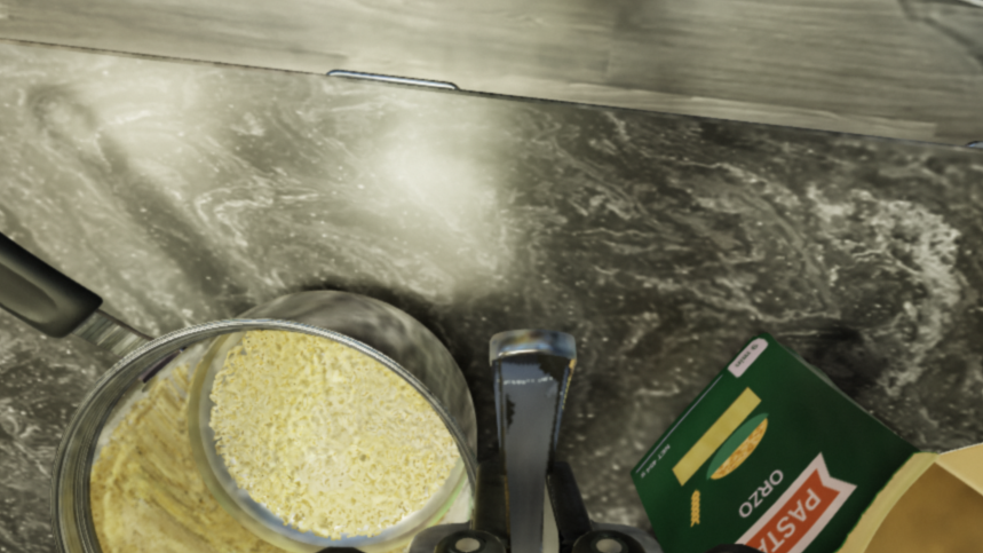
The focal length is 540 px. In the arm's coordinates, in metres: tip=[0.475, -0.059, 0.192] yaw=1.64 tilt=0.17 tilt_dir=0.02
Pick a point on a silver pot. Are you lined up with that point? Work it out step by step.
Silver pot: pixel (115, 543)
Going straight down, the gripper lands at: (510, 309)
Offset right in the image ≈ -0.174 m
Offset up in the image ≈ -0.083 m
Image right, in the arm's axes = (cos(yaw), sin(yaw)) = (cos(1.64), sin(1.64)) = (-0.069, 0.998)
Image up, in the arm's axes = (-sin(yaw), cos(yaw)) = (-0.998, -0.069)
Move = offset right * image right + offset up * image up = -0.174 * (-0.069, 0.998) + (-0.083) * (-0.998, -0.069) = (0.095, -0.168) m
New position = tip + move = (0.475, -0.059) + (0.095, -0.168) = (0.570, -0.227) m
Length of the move = sqrt(0.095^2 + (-0.168)^2) = 0.193 m
Lined up (within 0.02 m)? 0.193 >= 0.02, so no
